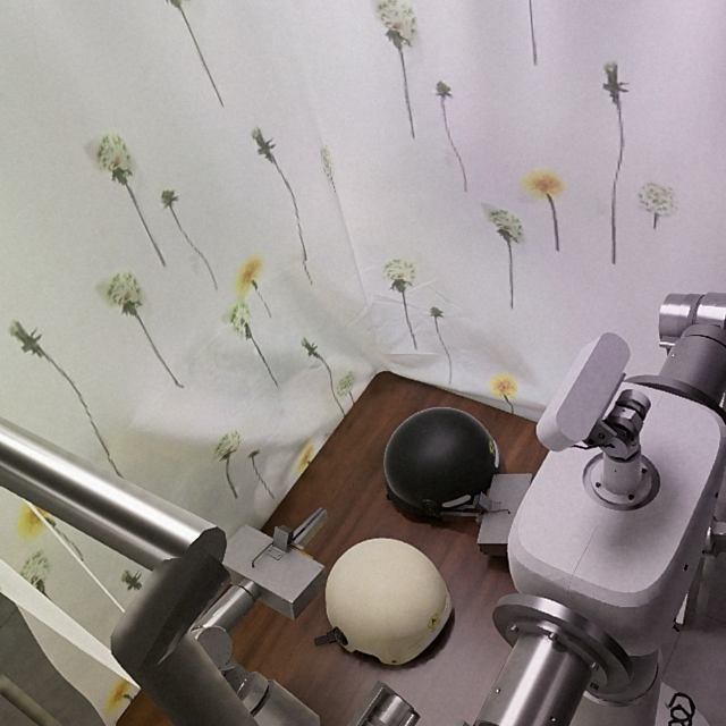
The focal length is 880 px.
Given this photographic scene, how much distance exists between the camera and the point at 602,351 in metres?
1.000

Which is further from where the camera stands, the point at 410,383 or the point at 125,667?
the point at 410,383

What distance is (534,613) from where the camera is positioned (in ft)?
3.345

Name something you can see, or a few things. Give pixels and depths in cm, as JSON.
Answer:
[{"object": "cream helmet", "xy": [368, 600], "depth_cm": 160.1}, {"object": "black helmet", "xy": [440, 448], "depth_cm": 176.4}]

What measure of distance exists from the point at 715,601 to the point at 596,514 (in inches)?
61.68

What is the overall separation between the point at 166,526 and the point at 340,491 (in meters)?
1.657

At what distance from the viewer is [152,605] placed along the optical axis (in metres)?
0.295

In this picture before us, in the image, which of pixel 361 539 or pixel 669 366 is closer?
pixel 669 366

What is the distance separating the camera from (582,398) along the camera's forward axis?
96.5cm

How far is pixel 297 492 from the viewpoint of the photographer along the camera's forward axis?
6.458 ft

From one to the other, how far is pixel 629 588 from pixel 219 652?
0.564m

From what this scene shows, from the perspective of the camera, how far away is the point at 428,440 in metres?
1.781

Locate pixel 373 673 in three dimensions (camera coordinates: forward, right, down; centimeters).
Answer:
(165.7, 2.0, 58.3)

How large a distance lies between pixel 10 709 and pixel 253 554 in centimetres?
159.7

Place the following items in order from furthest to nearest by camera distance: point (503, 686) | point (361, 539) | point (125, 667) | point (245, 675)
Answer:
point (361, 539)
point (245, 675)
point (503, 686)
point (125, 667)

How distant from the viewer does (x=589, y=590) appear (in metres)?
0.995

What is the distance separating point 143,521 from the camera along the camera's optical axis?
31.2cm

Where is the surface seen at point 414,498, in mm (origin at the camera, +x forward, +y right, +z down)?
(1808, 106, 278)
